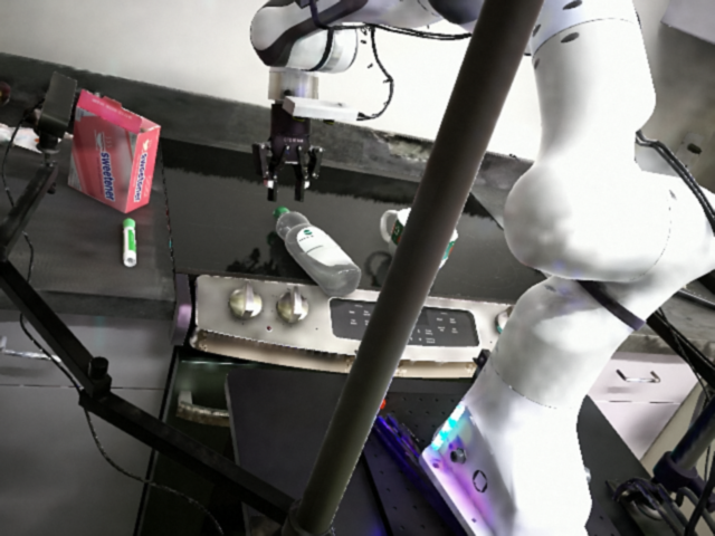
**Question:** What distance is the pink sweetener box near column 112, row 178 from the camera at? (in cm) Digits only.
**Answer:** 110.9

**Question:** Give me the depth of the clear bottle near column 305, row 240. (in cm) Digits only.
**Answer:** 113.0

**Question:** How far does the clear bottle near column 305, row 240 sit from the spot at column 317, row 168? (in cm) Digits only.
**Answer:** 17.5

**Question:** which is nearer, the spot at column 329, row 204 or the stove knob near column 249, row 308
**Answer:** stove knob near column 249, row 308

